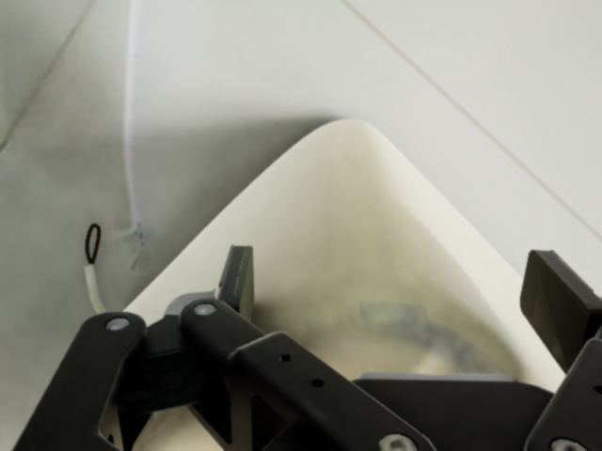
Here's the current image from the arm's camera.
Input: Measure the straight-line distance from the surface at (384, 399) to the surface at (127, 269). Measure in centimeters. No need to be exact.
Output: approximately 44 cm
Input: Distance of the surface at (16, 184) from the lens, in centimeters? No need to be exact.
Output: approximately 48 cm
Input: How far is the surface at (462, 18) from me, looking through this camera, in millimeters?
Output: approximately 407 mm
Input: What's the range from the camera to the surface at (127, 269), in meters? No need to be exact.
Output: approximately 0.50 m
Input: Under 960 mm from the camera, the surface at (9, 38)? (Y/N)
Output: Y
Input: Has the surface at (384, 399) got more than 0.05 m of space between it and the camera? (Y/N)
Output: Y
